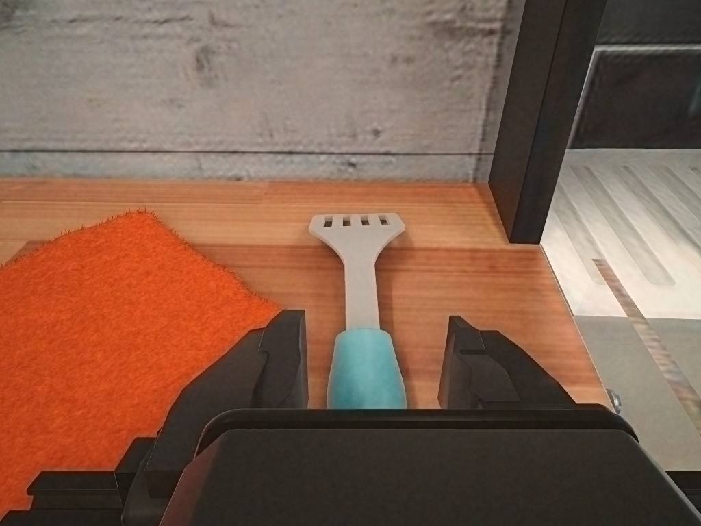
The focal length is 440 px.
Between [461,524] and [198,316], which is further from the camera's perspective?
[198,316]

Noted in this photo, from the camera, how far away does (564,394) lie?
65 millimetres

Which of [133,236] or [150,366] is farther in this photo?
[133,236]

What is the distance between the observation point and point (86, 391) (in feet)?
0.37

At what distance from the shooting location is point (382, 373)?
0.10 m

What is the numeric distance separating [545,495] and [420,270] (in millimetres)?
135

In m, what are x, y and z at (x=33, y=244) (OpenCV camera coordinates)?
(-0.122, -0.007, 0.171)

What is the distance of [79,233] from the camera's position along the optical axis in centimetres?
16.2

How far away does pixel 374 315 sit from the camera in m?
0.12

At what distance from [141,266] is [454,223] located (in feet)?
0.38

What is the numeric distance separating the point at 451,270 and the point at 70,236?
137 millimetres

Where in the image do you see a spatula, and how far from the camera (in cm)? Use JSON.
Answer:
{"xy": [356, 360], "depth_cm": 10.7}

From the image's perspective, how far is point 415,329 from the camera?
13.4cm

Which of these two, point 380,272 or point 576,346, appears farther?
point 380,272

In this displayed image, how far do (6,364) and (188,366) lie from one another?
0.05m

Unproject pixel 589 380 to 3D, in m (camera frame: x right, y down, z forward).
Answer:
(0.064, 0.032, 0.119)

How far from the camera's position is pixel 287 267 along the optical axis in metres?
0.16

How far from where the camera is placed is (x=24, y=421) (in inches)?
4.22
